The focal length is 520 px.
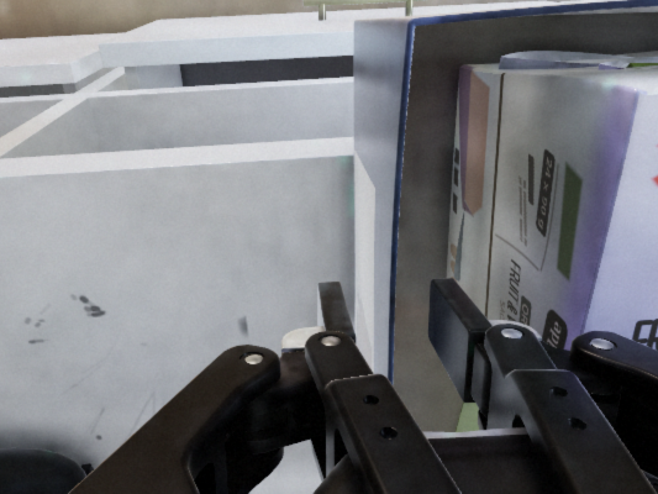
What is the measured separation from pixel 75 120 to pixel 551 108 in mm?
362

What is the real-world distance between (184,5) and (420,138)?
2.065ft

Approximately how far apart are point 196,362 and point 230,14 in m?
0.610

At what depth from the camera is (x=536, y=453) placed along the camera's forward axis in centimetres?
8.9

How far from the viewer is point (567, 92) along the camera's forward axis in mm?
161

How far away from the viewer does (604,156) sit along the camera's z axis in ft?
0.472

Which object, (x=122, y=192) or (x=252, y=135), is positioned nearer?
(x=122, y=192)

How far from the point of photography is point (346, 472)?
8.5cm

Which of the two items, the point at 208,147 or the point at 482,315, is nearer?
the point at 482,315

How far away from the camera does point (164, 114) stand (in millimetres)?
444

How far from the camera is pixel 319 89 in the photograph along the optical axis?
446 mm

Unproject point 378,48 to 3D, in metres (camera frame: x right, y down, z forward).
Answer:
(0.017, -0.070, 0.183)

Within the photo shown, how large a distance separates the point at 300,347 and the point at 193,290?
18.7 cm

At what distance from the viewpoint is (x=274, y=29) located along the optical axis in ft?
1.661

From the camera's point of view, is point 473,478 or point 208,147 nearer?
point 473,478

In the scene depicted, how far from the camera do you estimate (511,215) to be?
0.677 feet

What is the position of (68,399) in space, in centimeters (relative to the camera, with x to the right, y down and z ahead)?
(-17.0, 10.0, 33.3)
